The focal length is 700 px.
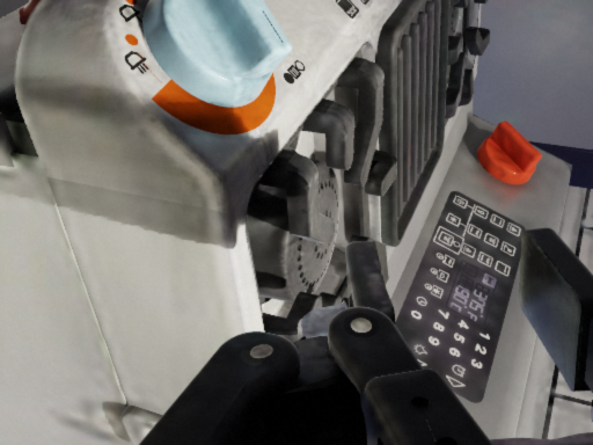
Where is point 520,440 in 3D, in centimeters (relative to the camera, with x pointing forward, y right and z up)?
(10.2, 3.2, -3.2)

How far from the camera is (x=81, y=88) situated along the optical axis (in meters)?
0.195

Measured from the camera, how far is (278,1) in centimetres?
24.5

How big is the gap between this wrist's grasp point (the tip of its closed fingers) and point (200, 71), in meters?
0.085

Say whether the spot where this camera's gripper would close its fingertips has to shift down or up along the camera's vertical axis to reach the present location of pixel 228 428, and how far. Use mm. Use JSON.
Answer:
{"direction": "down", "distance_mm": 20}

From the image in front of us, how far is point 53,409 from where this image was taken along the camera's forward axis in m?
0.321

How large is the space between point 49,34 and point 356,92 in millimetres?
140

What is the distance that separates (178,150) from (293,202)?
50 millimetres

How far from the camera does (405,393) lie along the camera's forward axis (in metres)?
0.099

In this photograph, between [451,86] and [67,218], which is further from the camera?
[451,86]

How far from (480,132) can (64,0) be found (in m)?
0.393

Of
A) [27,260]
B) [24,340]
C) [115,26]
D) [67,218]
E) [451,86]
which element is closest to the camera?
[115,26]

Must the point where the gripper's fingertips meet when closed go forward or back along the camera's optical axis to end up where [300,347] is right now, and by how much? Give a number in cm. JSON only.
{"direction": "back", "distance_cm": 4.0}

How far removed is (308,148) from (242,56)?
0.449 feet

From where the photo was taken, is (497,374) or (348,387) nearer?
(348,387)

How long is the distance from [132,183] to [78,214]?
0.031 metres

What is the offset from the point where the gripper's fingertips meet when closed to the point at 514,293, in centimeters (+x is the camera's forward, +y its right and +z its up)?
(25.9, 9.7, -3.3)

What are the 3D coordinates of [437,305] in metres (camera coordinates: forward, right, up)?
(0.407, 0.081, -0.048)

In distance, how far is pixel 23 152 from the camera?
220mm

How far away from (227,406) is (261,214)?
0.160 m

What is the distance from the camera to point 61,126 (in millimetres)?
205

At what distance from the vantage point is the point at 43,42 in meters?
0.200

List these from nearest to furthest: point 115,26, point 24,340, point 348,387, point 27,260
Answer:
point 348,387
point 115,26
point 27,260
point 24,340

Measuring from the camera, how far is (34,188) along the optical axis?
22.8 centimetres

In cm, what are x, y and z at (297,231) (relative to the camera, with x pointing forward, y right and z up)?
(23.5, 0.0, -0.3)

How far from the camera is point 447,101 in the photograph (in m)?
0.426

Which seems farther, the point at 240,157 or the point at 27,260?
the point at 27,260
